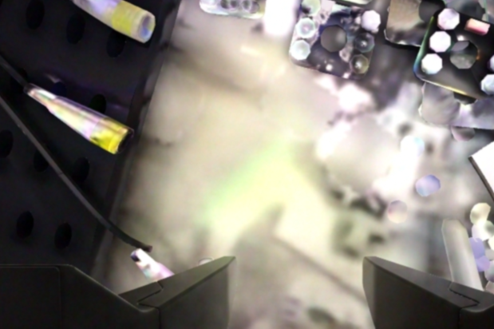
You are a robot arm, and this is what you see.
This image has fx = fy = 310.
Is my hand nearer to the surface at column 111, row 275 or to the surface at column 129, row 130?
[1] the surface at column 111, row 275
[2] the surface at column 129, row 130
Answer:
2
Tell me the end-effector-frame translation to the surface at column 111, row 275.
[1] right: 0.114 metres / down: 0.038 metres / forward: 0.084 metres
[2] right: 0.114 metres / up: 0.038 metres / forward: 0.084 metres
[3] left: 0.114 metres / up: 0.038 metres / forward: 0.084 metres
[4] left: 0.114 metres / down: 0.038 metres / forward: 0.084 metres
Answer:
4
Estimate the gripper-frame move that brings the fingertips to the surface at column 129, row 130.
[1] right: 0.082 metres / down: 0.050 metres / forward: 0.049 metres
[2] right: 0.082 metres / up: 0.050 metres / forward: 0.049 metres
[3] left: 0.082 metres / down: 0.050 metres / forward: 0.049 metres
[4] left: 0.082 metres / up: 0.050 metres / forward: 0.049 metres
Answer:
4
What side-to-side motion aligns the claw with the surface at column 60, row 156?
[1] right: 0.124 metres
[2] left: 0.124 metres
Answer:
2
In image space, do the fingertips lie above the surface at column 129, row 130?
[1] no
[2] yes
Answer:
1
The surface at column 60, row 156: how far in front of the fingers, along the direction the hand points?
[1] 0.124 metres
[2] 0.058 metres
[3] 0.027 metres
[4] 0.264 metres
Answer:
2
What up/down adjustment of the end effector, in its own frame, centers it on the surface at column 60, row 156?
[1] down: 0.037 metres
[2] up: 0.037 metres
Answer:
2
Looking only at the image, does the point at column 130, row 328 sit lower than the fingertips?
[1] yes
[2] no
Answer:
1
